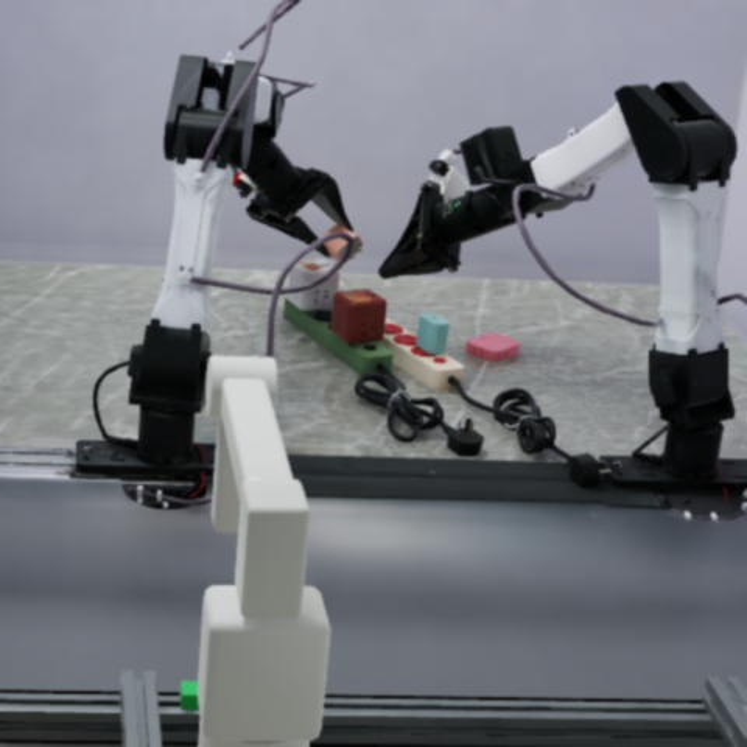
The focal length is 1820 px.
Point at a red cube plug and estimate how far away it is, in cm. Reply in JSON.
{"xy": [368, 321], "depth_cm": 239.2}
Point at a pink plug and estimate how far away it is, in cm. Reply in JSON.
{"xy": [494, 347], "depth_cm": 247.2}
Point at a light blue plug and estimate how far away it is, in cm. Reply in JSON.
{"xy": [430, 330], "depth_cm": 237.5}
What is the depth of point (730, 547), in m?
1.964
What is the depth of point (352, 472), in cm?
208.2
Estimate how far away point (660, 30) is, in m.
2.720
